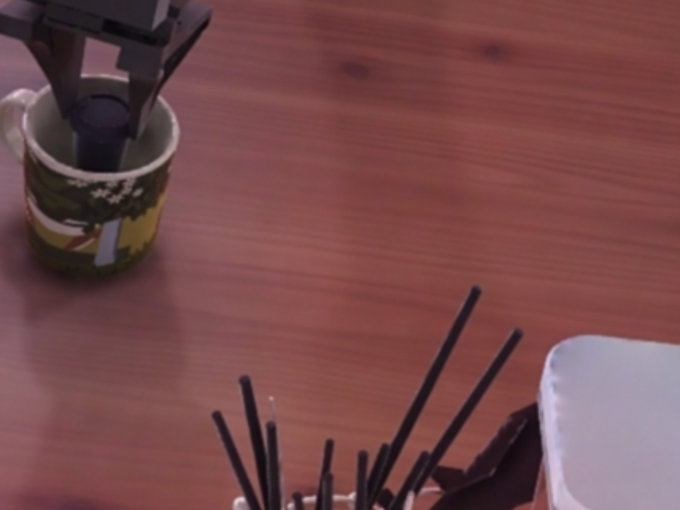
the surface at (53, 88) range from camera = 1.60 m
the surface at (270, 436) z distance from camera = 1.28 m
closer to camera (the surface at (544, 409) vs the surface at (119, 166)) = the surface at (544, 409)
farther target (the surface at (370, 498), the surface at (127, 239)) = the surface at (127, 239)
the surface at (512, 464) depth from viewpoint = 1.38 m
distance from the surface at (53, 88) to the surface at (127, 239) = 0.09 m
